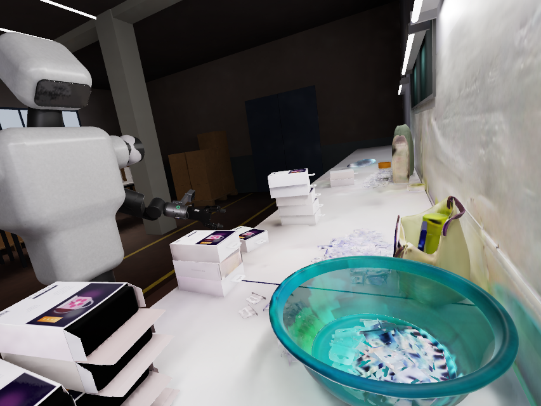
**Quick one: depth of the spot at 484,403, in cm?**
39.7 cm

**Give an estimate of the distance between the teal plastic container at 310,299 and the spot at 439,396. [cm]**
30.1 cm

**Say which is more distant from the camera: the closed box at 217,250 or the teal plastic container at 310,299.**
the closed box

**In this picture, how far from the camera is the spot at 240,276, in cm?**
81.9 cm

